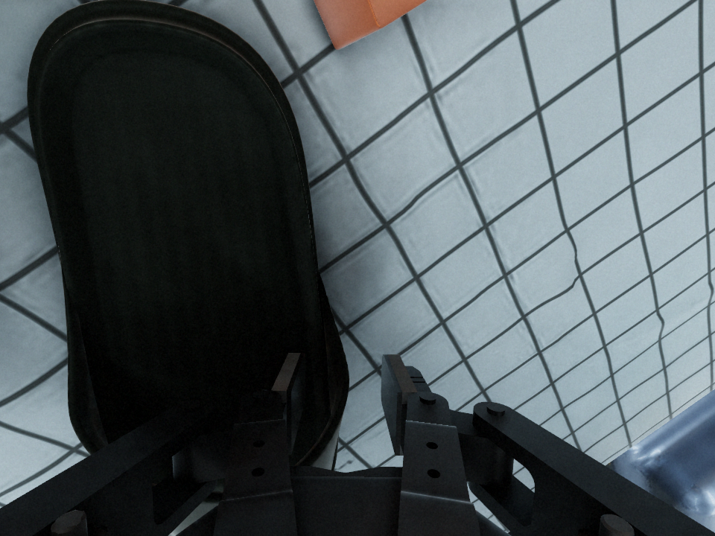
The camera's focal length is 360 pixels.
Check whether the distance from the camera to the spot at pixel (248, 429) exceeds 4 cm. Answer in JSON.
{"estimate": true}
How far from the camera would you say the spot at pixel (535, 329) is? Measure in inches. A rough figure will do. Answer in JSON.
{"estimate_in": 9}
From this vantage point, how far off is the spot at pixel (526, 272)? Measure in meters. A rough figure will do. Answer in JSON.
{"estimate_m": 0.22}
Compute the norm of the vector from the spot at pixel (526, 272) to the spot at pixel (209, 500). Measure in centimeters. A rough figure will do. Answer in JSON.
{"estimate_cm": 20}
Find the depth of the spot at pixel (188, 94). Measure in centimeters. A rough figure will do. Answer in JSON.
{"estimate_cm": 11}
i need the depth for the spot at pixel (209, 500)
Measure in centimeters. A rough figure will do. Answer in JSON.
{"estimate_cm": 11}
